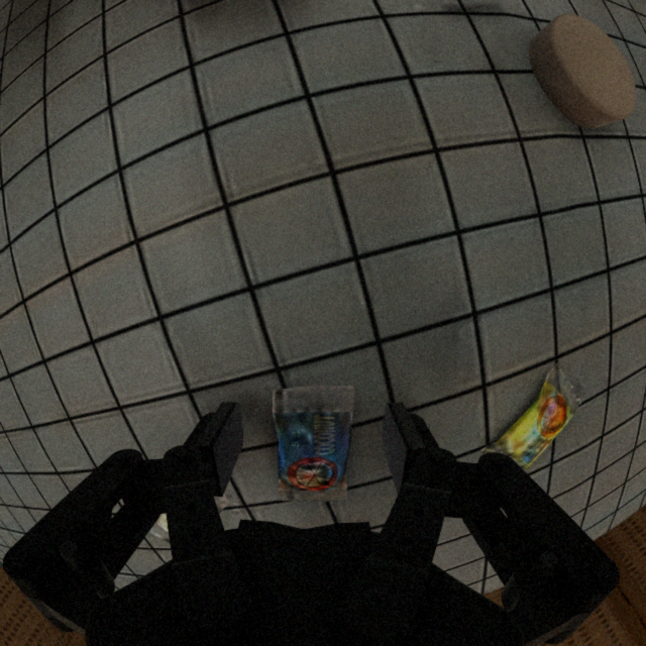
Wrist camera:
<question>Let me know the depth of the yellow wrapped candy near (525, 451). Measure in millimeters. Format: JSON</question>
<answer>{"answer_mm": 154}</answer>
<question>How far off is the blue wrapped candy near (302, 463) from whoever took this picture? Measure in millimeters. Format: JSON</question>
<answer>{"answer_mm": 151}</answer>
<question>What's the depth to point (469, 176)? Measure in millimeters. Format: JSON</question>
<answer>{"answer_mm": 129}</answer>
<question>What is the depth value of point (166, 558)? Measure in millimeters. Format: JSON</question>
<answer>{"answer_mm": 185}</answer>
<question>camera to point (75, 160) distance pls
Measure in millimeters. Format: JSON</question>
<answer>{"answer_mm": 124}</answer>
<question>Estimate the distance between the camera and point (506, 279). Measure in millimeters. Format: JSON</question>
<answer>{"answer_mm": 140}</answer>
<question>At what distance from the camera does point (33, 172) appear? Measure in millimeters. Format: JSON</question>
<answer>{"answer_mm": 124}</answer>
<question>What is the depth value of point (347, 427)? Measure in millimeters. Format: JSON</question>
<answer>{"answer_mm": 150}</answer>
